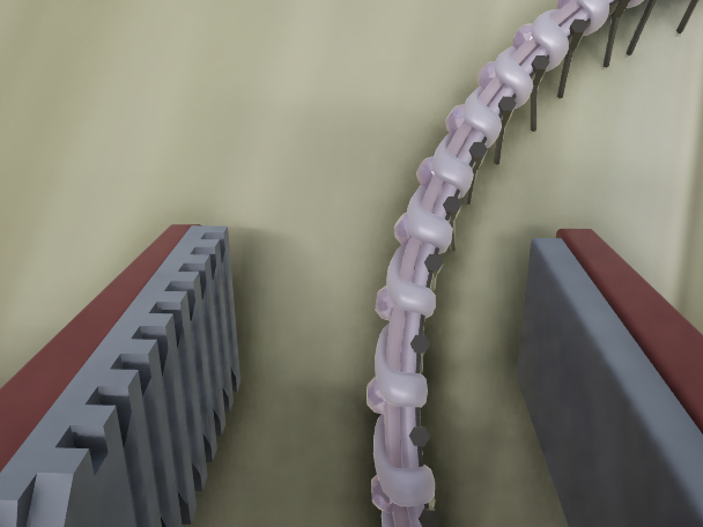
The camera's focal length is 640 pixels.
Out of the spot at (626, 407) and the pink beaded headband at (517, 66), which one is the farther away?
The pink beaded headband at (517, 66).
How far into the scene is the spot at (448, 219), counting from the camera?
71 mm.
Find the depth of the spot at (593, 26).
77 mm.
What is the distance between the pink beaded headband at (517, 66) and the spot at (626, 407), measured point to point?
45 mm.
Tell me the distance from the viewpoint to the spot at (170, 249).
64 mm.
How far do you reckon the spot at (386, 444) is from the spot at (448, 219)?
25 mm.
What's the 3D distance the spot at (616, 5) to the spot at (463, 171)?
30 mm.
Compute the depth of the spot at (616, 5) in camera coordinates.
78 mm.
